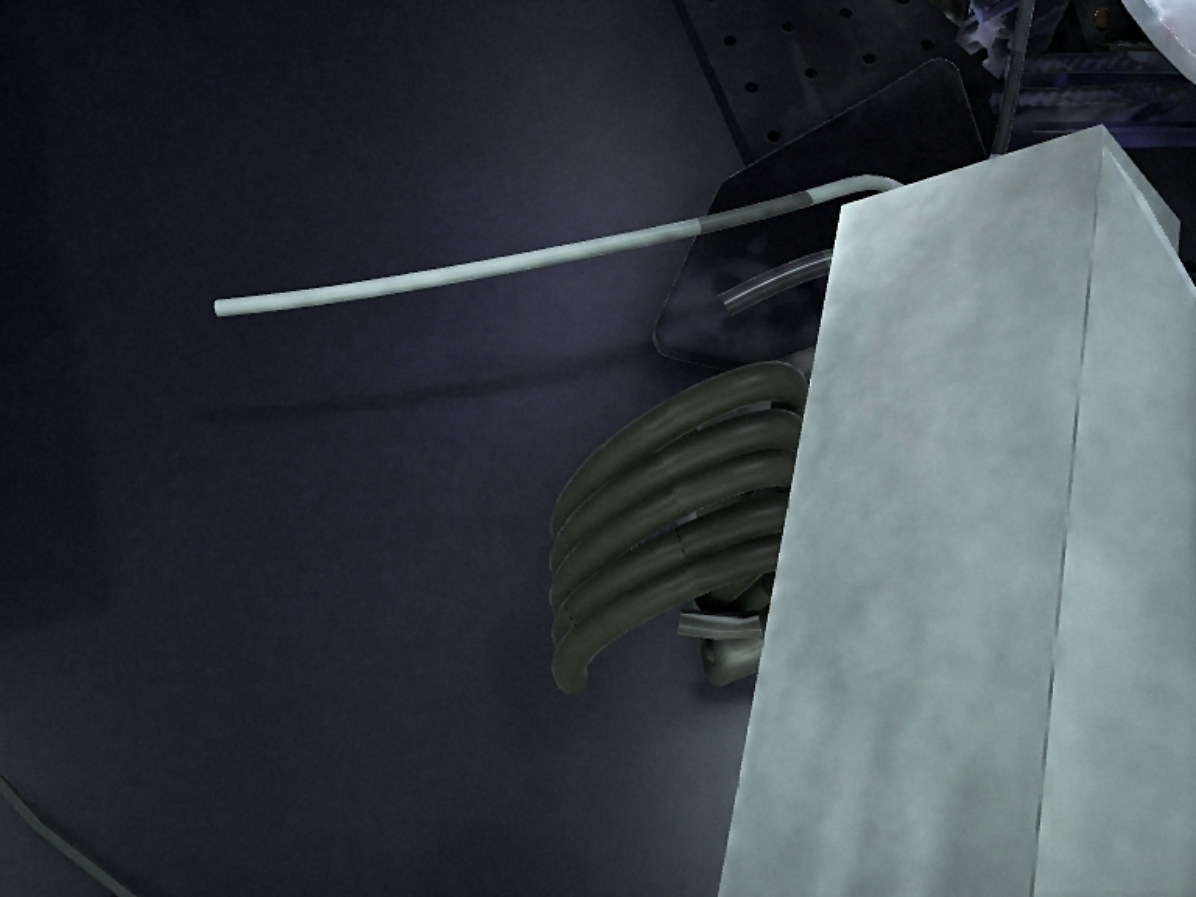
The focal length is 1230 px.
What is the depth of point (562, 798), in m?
0.39
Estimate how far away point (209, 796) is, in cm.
38.5
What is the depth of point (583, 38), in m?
0.52
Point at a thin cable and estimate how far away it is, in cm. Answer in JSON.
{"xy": [467, 273], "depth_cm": 38.1}
